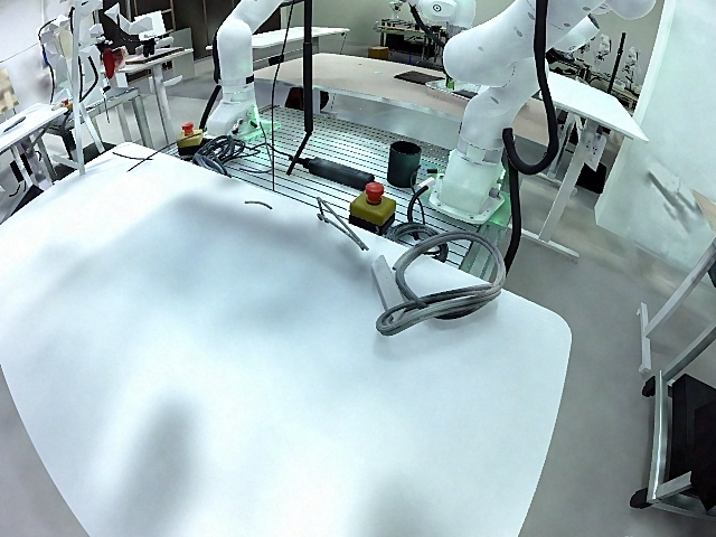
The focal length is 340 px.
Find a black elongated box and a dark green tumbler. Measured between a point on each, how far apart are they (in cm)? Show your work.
Black elongated box: at (348, 175), depth ≈ 81.7 cm
Dark green tumbler: at (406, 151), depth ≈ 85.2 cm
Offset in the image plane ≈ 16.9 cm
Depth offset = 85.2 - 81.7 = 3.5 cm
Total distance = √(offset in the image plane² + depth offset²) = √(16.9² + 3.5²) = 17.3 cm
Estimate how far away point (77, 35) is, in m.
0.494
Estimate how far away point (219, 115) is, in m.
0.977
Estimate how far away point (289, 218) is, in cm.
57.0
